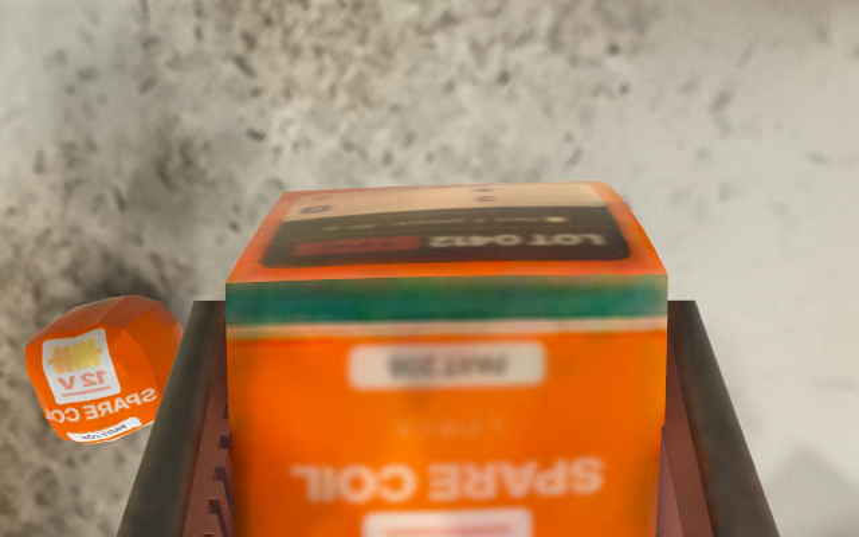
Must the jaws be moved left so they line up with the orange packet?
yes

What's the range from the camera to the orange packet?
about 23.4cm

